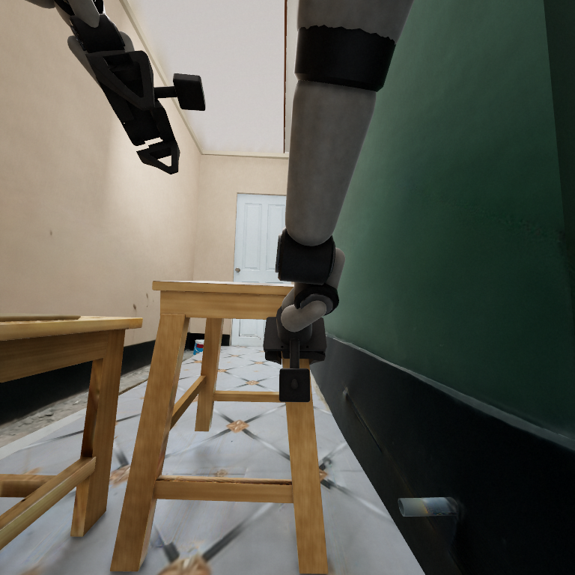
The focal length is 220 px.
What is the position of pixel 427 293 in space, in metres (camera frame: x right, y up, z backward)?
(0.322, -0.013, -0.499)

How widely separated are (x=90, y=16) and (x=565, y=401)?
787 mm

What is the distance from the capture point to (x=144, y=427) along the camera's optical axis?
40.0 cm

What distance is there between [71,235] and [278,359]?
4.608 feet

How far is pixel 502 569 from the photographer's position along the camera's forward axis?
0.277m

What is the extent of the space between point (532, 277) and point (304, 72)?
0.372m

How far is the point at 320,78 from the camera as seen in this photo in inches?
5.31

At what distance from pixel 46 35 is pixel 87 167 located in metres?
0.530

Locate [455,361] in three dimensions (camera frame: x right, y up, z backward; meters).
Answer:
(0.321, -0.142, -0.413)

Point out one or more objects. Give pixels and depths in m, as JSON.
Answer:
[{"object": "tall stool", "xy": [201, 301], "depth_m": 0.424}, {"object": "grey pipe stub", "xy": [442, 506], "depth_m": 0.350}, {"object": "wooden stool", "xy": [101, 341], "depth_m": 0.460}, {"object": "beige cloth", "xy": [50, 316], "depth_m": 0.347}]

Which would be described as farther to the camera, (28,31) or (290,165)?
(28,31)

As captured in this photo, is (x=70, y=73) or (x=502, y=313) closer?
(x=502, y=313)

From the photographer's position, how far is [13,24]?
875 mm

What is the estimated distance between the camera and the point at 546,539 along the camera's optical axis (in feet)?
0.793

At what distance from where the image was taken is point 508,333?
1.042 feet

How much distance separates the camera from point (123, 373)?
5.016 feet

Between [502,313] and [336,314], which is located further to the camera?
[336,314]

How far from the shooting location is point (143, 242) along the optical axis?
1720 mm
